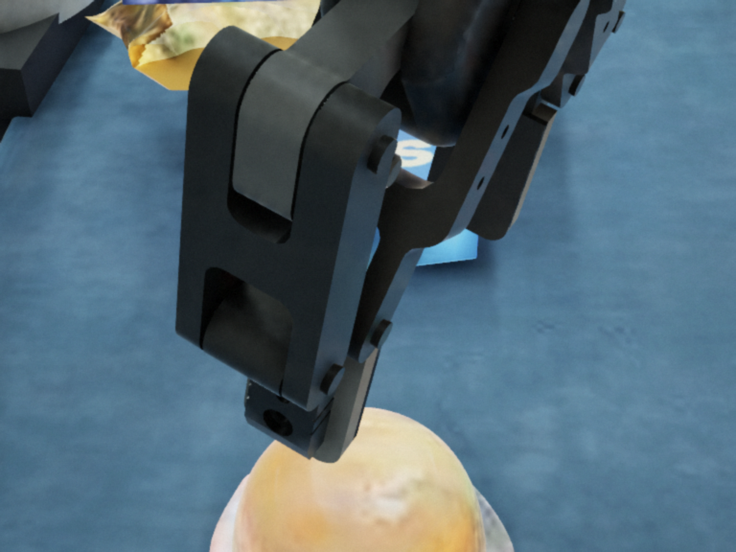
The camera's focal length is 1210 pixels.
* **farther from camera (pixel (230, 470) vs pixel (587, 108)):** pixel (587, 108)
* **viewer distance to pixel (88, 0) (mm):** 579
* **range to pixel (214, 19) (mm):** 475
